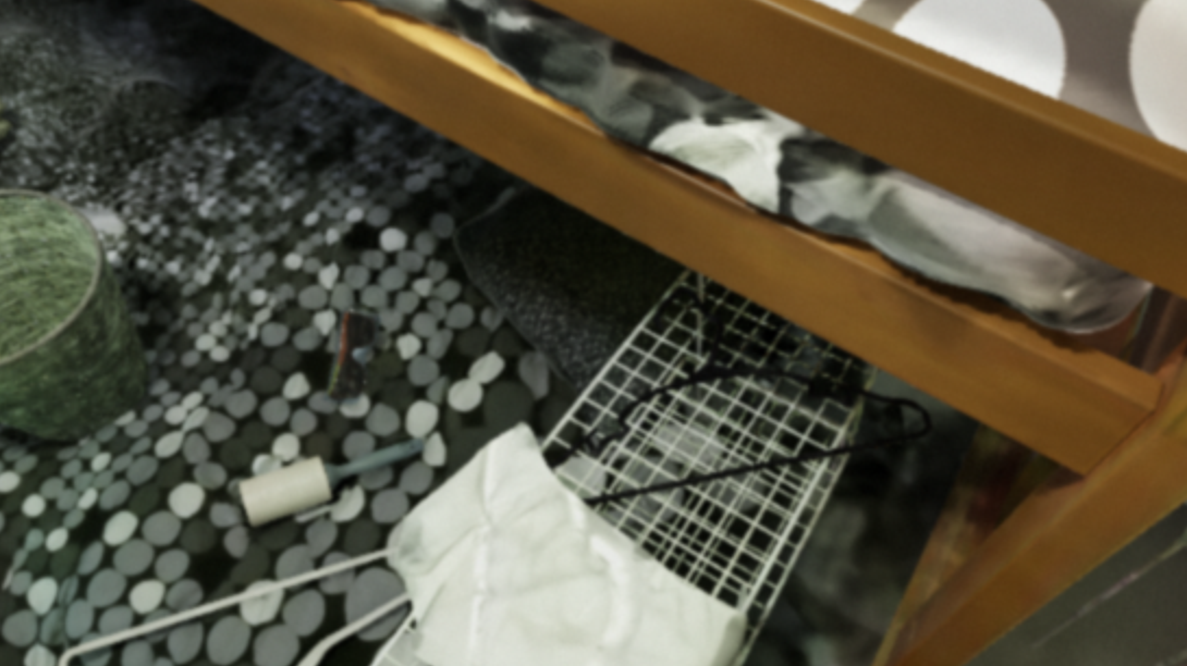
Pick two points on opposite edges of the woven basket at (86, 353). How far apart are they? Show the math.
True span ≈ 33.3 cm
Edge pixels: (63, 200), (63, 441)
Span in pixels = 441 - 200 = 241 px
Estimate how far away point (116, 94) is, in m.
1.487
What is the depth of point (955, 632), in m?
0.757
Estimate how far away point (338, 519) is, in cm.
113.8
